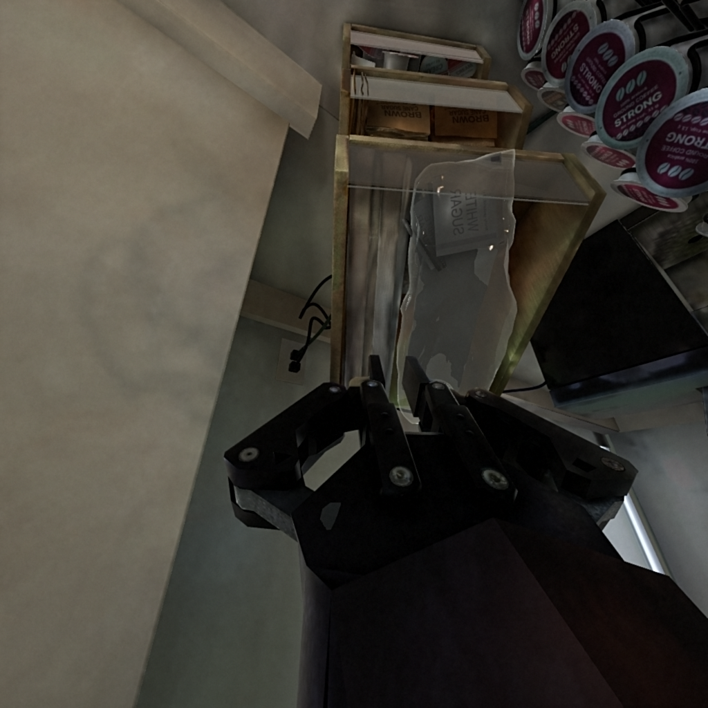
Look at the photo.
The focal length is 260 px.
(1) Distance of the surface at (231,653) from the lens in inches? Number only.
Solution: 15.5
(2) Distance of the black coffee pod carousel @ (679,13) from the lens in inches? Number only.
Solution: 6.6
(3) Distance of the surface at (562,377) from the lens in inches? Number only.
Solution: 20.9
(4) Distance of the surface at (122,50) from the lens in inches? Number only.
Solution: 8.3
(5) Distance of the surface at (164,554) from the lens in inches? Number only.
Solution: 4.3
